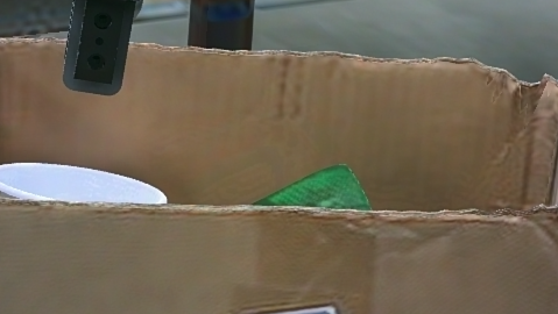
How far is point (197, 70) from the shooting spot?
45.76 inches

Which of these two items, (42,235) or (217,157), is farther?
(217,157)

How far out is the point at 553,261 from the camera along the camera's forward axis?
1.060 meters

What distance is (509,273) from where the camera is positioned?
3.483 ft

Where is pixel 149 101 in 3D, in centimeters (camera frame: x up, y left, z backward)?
(2.2, 5.2, -116.8)

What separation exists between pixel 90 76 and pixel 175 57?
0.312ft

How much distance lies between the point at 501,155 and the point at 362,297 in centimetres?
13.8

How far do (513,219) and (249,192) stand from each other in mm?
163

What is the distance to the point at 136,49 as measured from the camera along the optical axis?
1.160 meters

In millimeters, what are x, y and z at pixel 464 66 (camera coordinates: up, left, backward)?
(36, -73, -1162)

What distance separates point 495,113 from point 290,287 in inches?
5.94

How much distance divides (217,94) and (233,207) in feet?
0.424

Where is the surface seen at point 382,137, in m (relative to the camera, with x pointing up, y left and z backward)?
(0.008, -0.042, -1.173)

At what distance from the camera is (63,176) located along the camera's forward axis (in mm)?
1176

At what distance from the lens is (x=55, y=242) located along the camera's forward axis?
1049 millimetres

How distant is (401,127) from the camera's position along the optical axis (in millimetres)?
1171

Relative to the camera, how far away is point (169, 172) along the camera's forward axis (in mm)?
1180

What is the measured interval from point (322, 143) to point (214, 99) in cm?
4.7

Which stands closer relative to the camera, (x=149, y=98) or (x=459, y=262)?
(x=459, y=262)

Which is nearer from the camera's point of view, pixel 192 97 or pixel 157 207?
pixel 157 207

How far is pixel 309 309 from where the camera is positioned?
3.500ft
